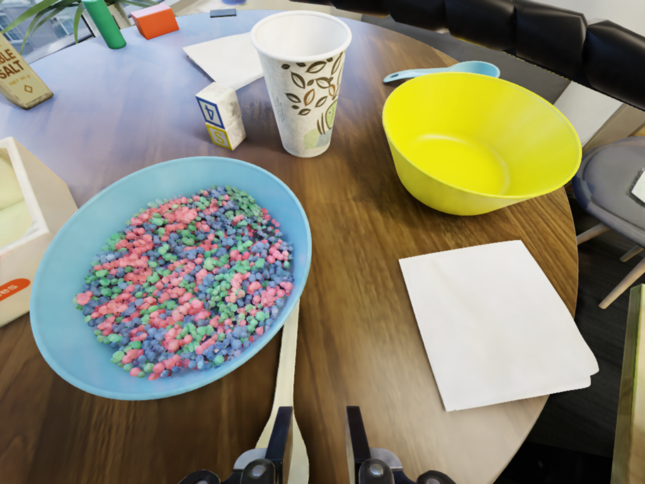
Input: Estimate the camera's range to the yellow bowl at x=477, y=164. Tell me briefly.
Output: It's roughly 31.3 cm from the lens.
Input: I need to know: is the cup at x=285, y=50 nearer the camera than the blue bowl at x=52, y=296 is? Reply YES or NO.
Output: NO
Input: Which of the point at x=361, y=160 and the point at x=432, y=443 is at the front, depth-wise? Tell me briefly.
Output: Going with the point at x=432, y=443.
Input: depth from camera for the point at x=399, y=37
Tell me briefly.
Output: About 47.6 cm.
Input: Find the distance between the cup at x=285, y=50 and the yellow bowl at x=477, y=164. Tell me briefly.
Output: Approximately 24.2 cm.
